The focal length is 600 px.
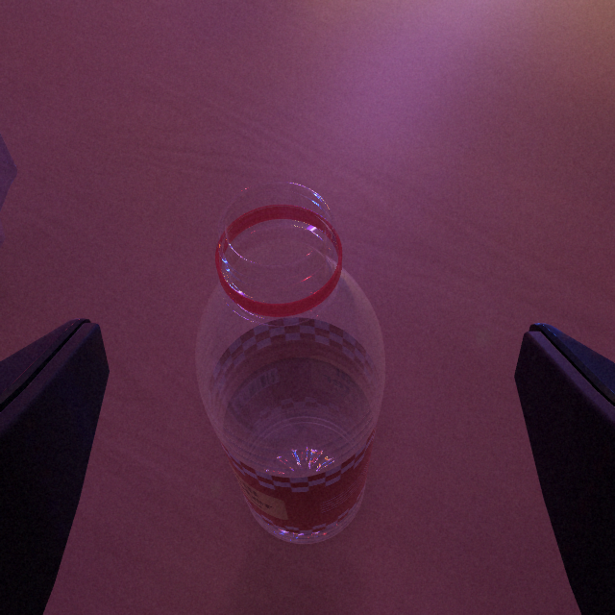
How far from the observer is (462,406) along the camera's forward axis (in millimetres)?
352

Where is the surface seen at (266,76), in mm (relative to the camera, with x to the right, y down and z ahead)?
(-35, -197, 513)

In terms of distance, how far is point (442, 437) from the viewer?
1.123 ft

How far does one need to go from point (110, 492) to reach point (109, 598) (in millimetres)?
53

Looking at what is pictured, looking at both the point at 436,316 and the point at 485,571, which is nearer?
the point at 485,571

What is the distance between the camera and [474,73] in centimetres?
50.8

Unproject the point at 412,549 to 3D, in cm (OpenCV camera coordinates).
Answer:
(5.4, 12.5, 31.1)

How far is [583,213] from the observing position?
42.5 centimetres

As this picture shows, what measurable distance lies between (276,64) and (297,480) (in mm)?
415

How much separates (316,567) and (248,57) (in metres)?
0.419

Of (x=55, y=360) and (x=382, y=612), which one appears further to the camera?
(x=382, y=612)

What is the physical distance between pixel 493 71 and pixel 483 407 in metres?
0.307

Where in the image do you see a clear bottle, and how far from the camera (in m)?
(307,353), 0.157 m

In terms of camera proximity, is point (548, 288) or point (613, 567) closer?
point (613, 567)

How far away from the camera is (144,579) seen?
307 millimetres

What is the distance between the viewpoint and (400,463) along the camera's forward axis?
0.335 meters

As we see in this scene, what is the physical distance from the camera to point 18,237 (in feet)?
1.403

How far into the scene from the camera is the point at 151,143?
47.4cm
